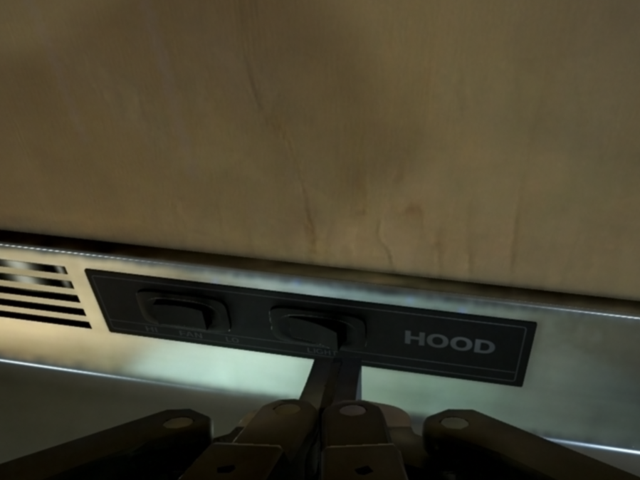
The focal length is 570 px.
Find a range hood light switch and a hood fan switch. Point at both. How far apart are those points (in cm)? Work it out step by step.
Range hood light switch: pixel (321, 328), depth ~ 17.8 cm
Hood fan switch: pixel (175, 310), depth ~ 18.6 cm
Offset across the image ~ 4.9 cm
Depth offset = 18.6 - 17.8 = 0.8 cm
Straight-line distance = sqrt(offset across the image**2 + depth offset**2) = sqrt(4.9**2 + 0.8**2) = 5.0 cm
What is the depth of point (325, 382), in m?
0.131
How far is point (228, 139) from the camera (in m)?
0.152
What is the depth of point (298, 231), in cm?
16.7
